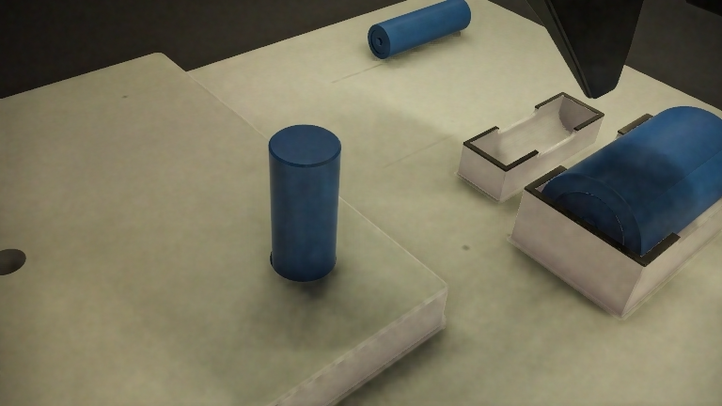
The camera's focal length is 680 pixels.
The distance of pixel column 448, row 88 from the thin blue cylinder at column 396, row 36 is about 3.1cm.
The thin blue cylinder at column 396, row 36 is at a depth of 27.7cm.
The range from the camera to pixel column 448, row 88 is 27.0cm.
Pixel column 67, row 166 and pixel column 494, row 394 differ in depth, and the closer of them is pixel column 494, row 394.
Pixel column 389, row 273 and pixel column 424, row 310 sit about 1.3cm from each other.
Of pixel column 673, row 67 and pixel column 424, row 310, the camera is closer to pixel column 424, row 310.
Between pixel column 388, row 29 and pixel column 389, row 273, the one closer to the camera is pixel column 389, row 273.
